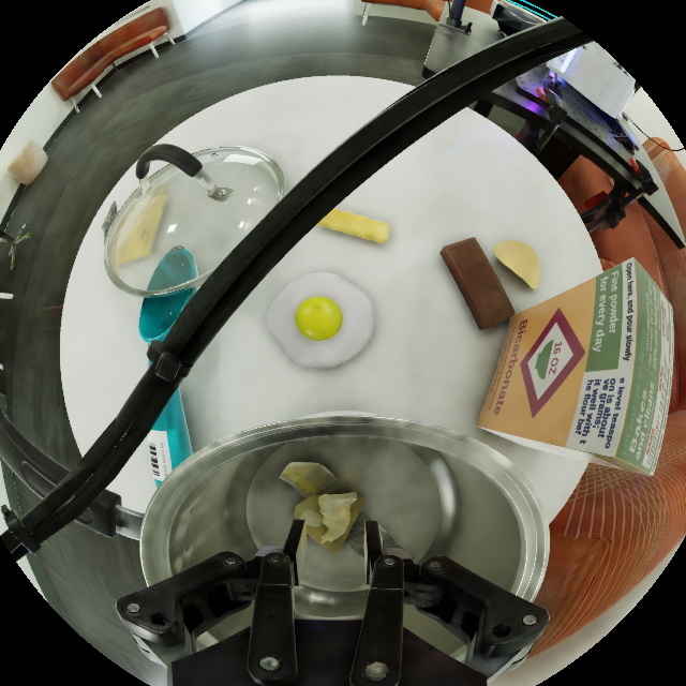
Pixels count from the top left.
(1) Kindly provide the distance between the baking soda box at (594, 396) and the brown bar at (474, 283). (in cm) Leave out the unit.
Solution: 12.0
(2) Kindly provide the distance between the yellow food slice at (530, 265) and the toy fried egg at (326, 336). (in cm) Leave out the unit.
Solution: 17.7
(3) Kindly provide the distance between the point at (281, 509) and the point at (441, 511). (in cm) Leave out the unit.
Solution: 11.2
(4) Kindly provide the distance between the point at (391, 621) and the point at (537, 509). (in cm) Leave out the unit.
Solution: 6.7
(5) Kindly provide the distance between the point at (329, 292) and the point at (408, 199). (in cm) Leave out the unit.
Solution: 10.8
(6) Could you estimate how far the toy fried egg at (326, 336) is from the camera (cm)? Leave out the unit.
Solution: 17.2
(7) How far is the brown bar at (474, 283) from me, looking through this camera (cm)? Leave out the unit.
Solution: 17.7
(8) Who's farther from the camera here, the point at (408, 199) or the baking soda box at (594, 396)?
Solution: point at (408, 199)
